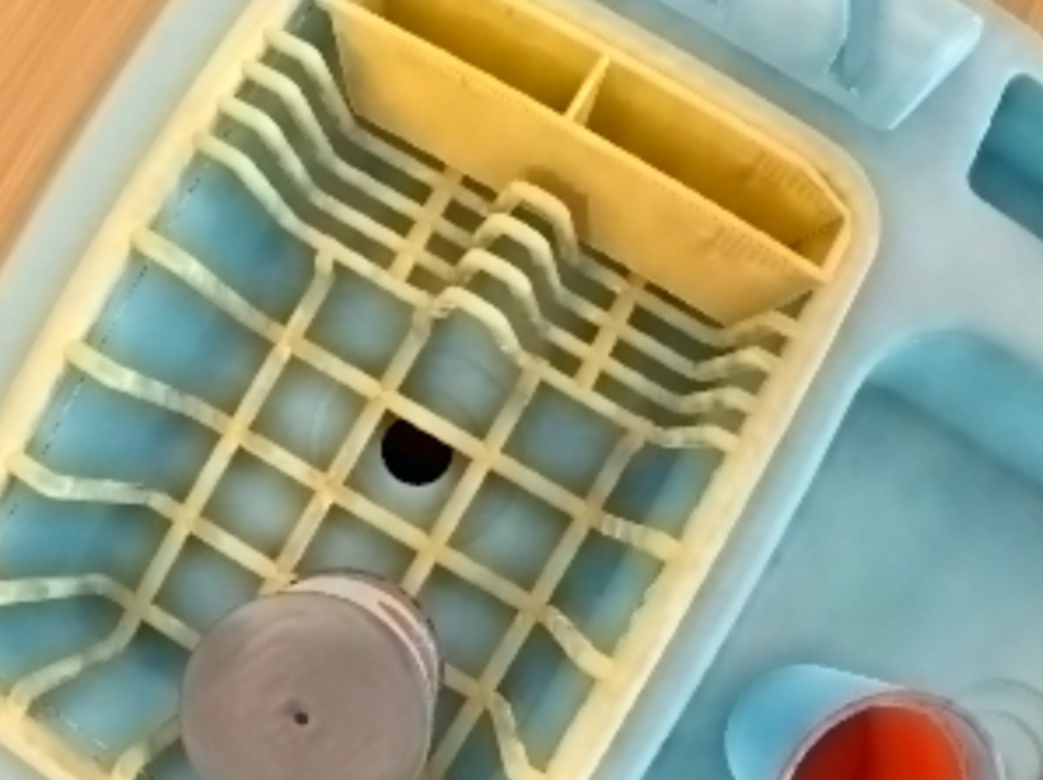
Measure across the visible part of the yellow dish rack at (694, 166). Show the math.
Actual span ≈ 13.2 cm
Edge pixels: (80, 259), (689, 607)
Apparent span = √((689 − 80)² + (607 − 259)²) = 701 px
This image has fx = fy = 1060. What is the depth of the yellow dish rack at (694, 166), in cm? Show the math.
Depth = focal length × actual span ÷ apparent span = 1060 × 13.2 ÷ 701 = 20.0 cm
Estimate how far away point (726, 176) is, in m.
0.212
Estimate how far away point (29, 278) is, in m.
0.199
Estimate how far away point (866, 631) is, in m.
0.252
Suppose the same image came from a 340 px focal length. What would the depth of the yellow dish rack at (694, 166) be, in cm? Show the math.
Depth = focal length × actual span ÷ apparent span = 340 × 13.2 ÷ 701 = 6.4 cm
